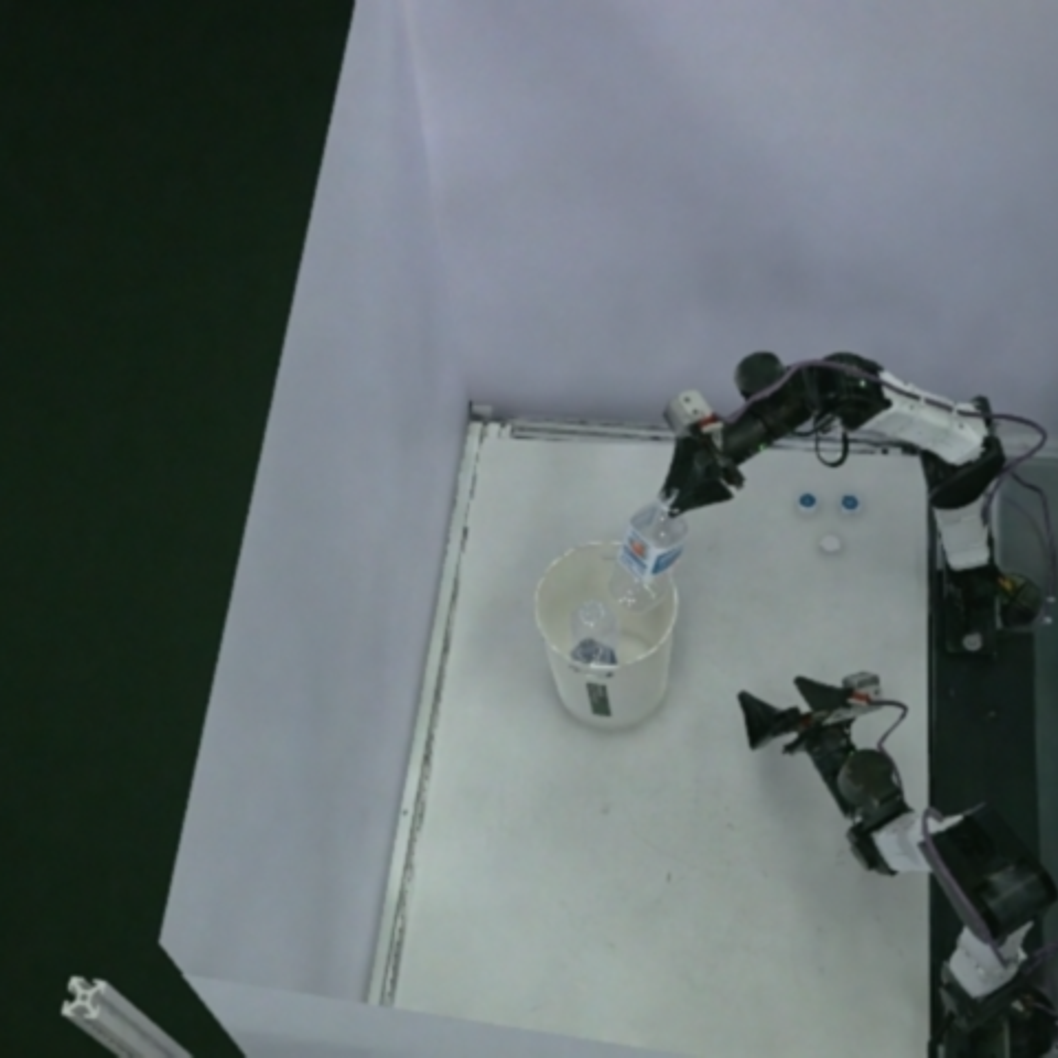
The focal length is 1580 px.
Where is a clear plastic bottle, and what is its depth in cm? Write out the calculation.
Position in the image: (629, 583)
Endpoints: (624, 539), (678, 560)
Apparent span = sqrt((678 - 624)**2 + (560 - 539)**2) = 58 px
Actual span ~ 7.4 cm
Depth = focal length * actual span / apparent span = 1580 * 7.4 / 58 = 201.6 cm
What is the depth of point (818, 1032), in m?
2.05
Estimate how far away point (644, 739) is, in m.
2.29
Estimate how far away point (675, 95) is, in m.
1.99
